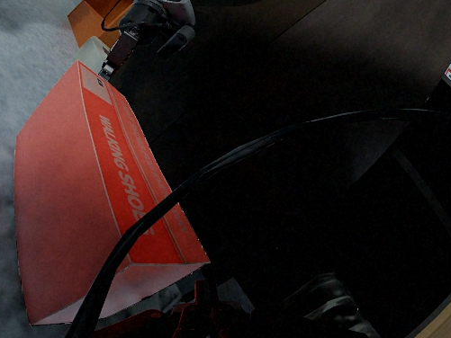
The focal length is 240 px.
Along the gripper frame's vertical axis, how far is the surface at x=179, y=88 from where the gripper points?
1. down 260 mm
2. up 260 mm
2
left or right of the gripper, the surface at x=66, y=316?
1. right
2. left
2
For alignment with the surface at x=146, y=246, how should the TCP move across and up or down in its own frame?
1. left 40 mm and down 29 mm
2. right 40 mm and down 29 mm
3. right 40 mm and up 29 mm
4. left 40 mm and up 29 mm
4
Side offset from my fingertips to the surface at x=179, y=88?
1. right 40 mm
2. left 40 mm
2
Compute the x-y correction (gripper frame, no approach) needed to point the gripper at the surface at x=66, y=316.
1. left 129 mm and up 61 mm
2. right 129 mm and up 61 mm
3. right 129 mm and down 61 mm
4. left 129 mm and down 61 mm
4
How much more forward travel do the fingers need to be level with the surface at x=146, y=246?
8 mm
